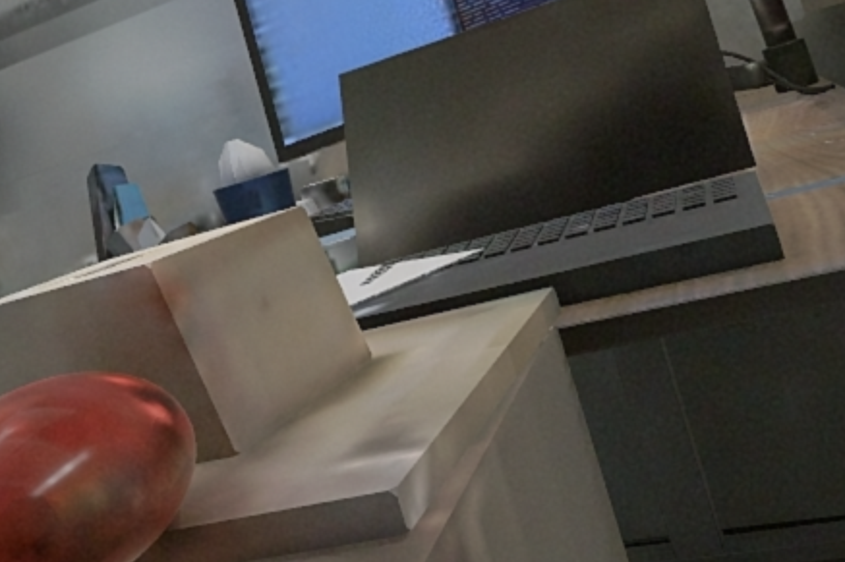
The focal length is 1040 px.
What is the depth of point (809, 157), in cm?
71.8
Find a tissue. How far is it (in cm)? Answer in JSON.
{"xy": [256, 161], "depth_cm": 94.6}
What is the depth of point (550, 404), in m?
0.403
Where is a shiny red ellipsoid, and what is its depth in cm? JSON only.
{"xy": [111, 472], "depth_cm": 25.3}
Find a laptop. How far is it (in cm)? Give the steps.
Pixel: (532, 130)
Edge pixels: (353, 223), (738, 105)
Size in the image = √((738 - 353)² + (223 - 105)²) = 403 px
Actual size ≈ 26.5 cm
Depth = focal length × actual size / size in the image = 1040 × 26.5 / 403 = 68.4 cm
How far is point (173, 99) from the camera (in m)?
2.218
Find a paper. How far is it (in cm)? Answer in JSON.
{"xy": [410, 269], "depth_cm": 61.8}
